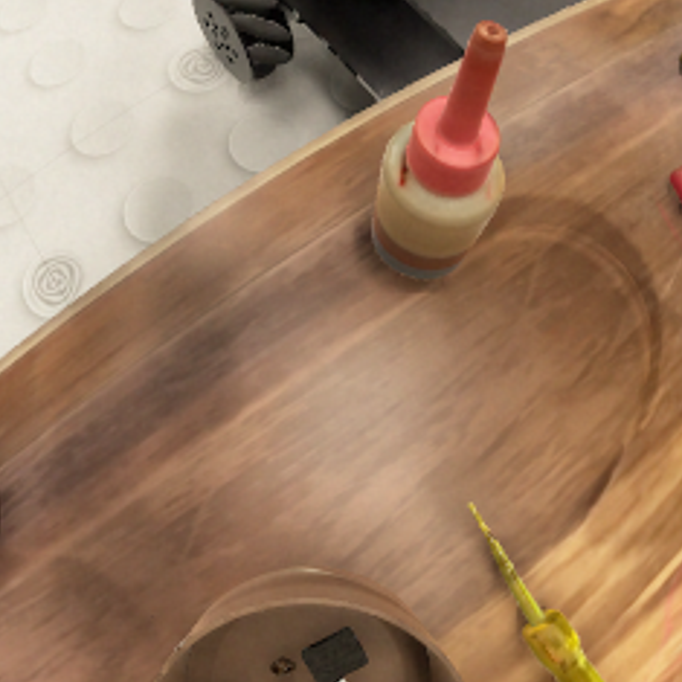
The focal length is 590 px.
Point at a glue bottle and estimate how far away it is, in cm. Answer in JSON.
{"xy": [413, 216], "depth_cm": 16.9}
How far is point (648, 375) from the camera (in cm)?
21.9
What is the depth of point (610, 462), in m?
0.215
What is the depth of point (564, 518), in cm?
21.3
